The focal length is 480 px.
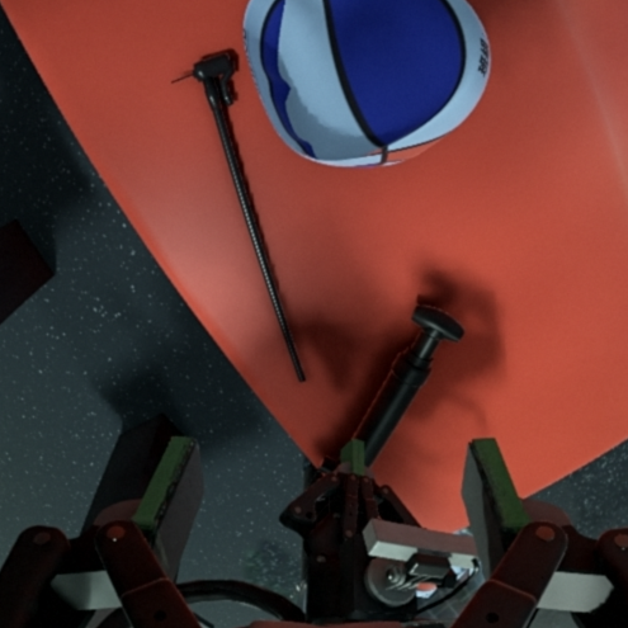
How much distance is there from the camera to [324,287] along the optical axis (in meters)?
0.42

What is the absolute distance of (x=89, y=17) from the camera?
0.31m

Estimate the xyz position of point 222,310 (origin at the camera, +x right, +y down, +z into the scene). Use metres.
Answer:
(-0.081, -0.003, 0.425)

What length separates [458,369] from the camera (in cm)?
46.2

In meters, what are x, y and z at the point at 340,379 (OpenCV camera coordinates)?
(0.025, 0.063, 0.461)

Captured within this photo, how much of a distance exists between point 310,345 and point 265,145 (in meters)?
0.18

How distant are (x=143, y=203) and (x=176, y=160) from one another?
1.83 inches

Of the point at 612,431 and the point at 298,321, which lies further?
the point at 612,431

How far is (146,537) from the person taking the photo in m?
0.11

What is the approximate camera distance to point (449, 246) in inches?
15.99

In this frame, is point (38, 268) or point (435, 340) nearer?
point (435, 340)

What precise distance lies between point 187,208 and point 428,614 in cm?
91.2

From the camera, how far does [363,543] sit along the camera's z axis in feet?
1.05

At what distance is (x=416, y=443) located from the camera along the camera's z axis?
1.644 feet

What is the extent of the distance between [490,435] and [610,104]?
367 millimetres

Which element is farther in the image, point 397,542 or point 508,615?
point 397,542

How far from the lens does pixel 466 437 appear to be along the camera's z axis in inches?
19.75
